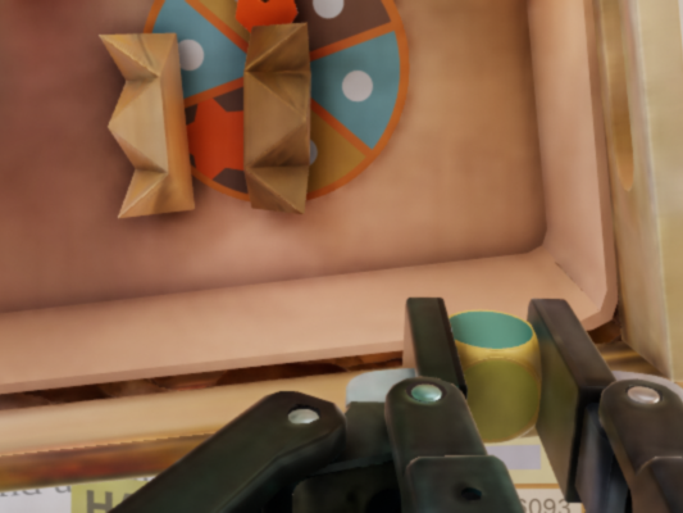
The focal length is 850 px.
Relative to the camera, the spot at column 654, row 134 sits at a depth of 7.6in.
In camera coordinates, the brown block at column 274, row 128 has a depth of 11.2in.
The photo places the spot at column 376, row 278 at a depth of 12.1in.
